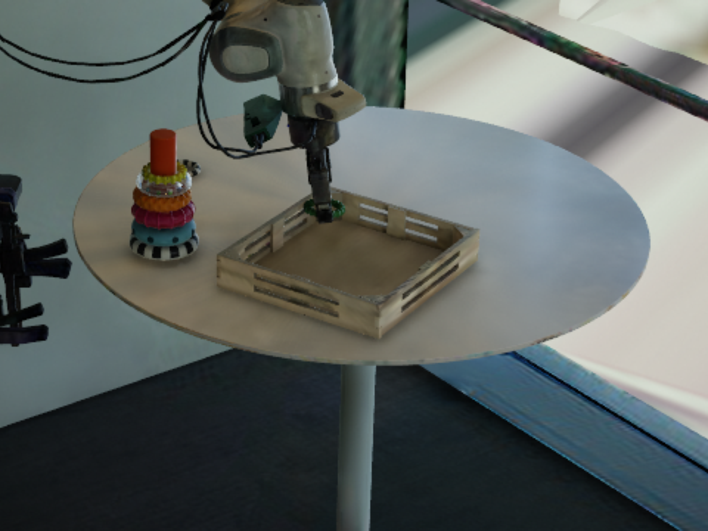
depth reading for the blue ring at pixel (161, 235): 3.2 m
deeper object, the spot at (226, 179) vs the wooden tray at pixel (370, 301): the spot at (226, 179)
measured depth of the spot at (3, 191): 3.5 m
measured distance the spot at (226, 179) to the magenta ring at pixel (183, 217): 0.3 m
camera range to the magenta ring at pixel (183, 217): 3.2 m
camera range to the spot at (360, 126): 3.7 m
